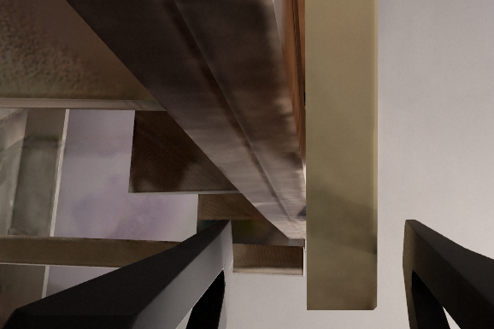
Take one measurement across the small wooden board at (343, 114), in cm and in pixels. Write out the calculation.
True size ≈ 1.7 cm
Edge pixels: (306, 114), (377, 114)
Apparent size = 377 − 306 = 71 px
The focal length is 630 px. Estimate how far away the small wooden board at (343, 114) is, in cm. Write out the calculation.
Depth = focal length × true size / apparent size = 630 × 1.7 / 71 = 15.1 cm
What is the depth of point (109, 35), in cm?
15.0
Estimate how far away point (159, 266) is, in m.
0.115
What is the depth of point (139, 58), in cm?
16.5
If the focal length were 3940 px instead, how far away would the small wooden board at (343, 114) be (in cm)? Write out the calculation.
Depth = focal length × true size / apparent size = 3940 × 1.7 / 71 = 94.3 cm
